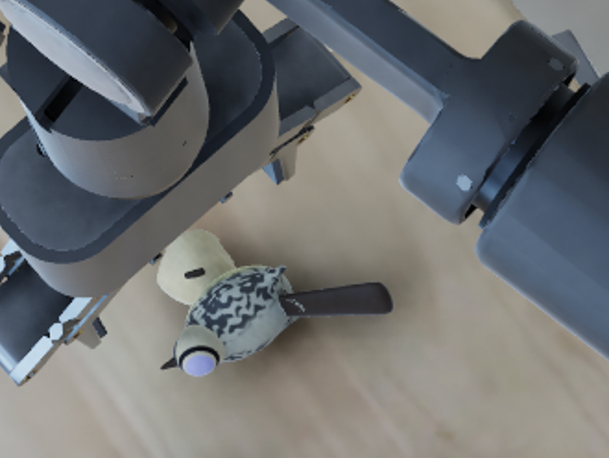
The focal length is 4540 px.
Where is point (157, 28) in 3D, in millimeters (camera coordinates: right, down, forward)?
(-36, -50, 1122)

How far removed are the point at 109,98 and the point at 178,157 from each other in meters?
0.089

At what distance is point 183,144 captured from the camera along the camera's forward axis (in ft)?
4.040

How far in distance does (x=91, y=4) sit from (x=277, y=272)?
15.58 inches

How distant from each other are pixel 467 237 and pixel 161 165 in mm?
302

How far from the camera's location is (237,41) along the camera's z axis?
1287mm

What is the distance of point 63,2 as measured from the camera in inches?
43.95

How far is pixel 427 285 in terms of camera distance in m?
1.515

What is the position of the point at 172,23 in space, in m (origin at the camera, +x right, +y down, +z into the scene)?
(-0.033, -0.052, 1.138)

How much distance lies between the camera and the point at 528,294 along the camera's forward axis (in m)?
1.129

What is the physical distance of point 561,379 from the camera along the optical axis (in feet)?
4.866

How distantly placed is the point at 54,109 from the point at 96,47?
3.09 inches

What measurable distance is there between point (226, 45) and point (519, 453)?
0.245m

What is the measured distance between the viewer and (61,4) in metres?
1.116

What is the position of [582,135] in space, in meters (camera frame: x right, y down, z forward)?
(0.068, -0.023, 1.109)

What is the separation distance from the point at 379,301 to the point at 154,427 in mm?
92

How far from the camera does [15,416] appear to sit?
60.95 inches

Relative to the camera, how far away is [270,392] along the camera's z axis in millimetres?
1518
